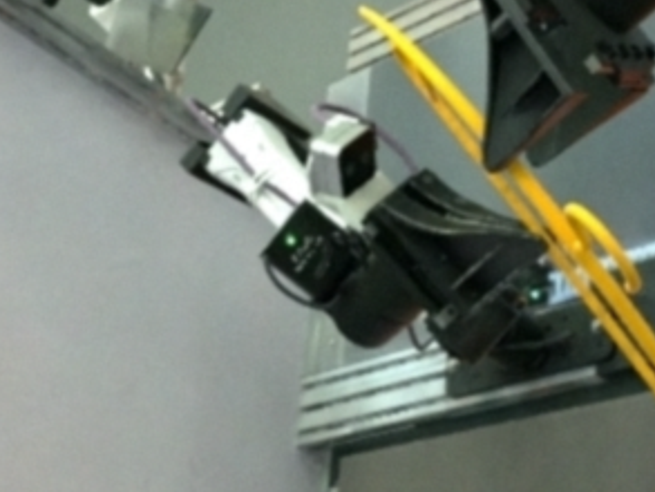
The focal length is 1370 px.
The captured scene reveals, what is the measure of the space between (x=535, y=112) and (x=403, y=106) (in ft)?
3.14

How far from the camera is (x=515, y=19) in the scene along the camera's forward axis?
779mm

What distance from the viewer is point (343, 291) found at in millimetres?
1029

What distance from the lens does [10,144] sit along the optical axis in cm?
140.8

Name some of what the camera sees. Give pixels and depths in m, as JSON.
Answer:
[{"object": "empty yellow hanger", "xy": [559, 222], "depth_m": 0.814}]

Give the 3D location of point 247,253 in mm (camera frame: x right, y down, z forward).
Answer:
(-97, 9, 1646)

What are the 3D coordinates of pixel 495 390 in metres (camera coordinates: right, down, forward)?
(0.174, 0.151, 1.443)

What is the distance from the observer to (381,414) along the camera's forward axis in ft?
5.08

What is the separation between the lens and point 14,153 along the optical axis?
1.41 meters

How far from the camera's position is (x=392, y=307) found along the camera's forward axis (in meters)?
0.99

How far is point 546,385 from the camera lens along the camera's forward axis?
1.40 m

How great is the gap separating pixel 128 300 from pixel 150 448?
0.529 ft

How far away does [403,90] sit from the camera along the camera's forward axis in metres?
1.77

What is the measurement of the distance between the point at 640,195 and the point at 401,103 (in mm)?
417
